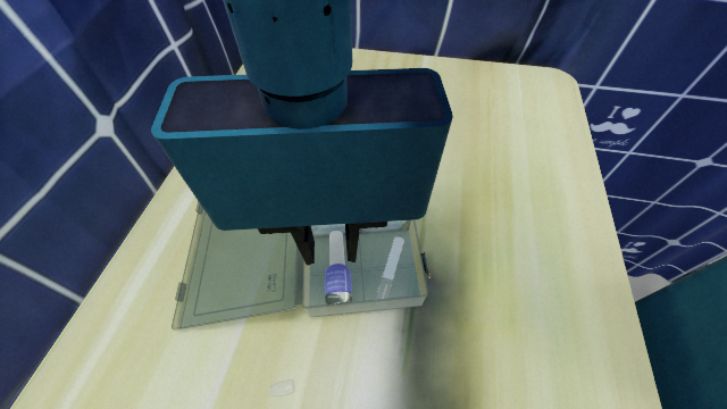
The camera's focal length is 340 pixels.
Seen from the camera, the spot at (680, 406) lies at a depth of 13 in.
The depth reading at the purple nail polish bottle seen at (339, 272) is 14 in.
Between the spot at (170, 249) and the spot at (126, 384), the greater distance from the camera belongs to the spot at (170, 249).
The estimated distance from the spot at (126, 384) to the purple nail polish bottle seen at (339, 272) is 9 in.
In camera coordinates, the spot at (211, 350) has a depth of 14 in.
